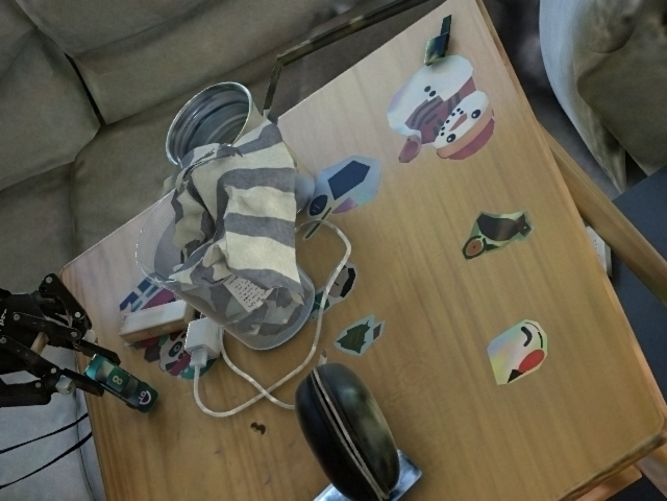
[request] Determine whether the striped cloth at pixel (215, 231) is located at a distance greater than 16 ft from the camera.
(1) No
(2) Yes
[reply] 1
[request] The black case at pixel (332, 423) further away than the spot at (621, 275)?
(1) No
(2) Yes
[reply] 1
[request] distance from camera to the rectangular wooden block at pixel (177, 320)?
(1) 3.9 ft
(2) 7.9 ft
[reply] 2
[request] From this vantage point, how far off is the white cable at pixel (278, 403)?
(1) 3.9 ft
(2) 7.4 ft
(3) 2.1 ft
[reply] 2
[request] camera to the bent dark strip at pixel (436, 50) distance pls
(1) 3.6 ft
(2) 7.9 ft
(3) 0.8 ft
(4) 1.7 ft
[reply] 2
[request] Say whether the white charger at pixel (202, 350) is located less than 4.4 ft from the camera that shot this.
(1) No
(2) Yes
[reply] 1
